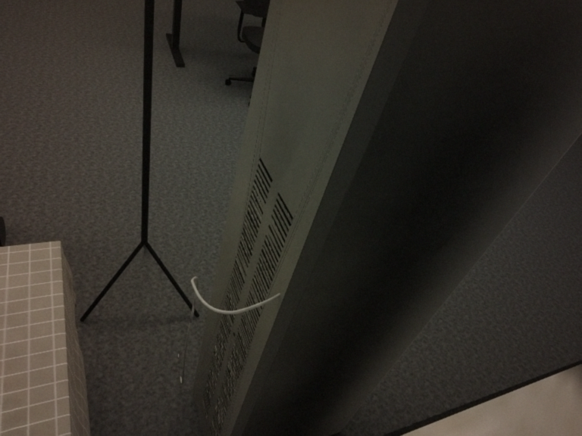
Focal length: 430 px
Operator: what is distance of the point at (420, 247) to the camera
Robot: 0.88 m
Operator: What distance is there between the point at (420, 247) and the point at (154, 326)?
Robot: 1.39 m
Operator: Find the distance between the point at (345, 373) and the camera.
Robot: 1.26 m
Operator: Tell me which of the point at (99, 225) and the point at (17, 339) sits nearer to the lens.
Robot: The point at (17, 339)
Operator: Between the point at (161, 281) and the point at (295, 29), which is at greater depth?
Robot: The point at (161, 281)
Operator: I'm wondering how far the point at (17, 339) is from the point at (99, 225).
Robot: 1.35 m
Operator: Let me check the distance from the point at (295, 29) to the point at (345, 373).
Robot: 0.96 m
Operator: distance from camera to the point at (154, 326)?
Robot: 1.89 m
